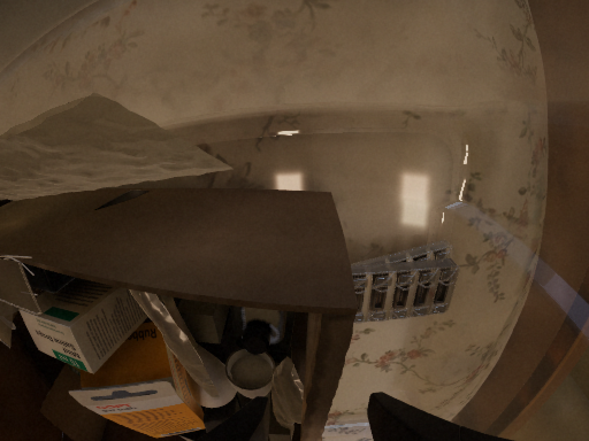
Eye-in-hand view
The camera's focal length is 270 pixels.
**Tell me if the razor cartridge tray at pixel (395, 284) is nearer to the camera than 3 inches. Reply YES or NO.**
NO.

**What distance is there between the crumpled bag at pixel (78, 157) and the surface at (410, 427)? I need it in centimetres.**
13.3 centimetres.

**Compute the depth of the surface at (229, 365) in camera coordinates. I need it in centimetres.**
16.2 centimetres.

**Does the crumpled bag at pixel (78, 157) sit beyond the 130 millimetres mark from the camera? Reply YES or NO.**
NO.

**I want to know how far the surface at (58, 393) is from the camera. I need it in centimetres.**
16.2 centimetres.

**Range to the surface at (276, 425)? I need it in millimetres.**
158 millimetres.

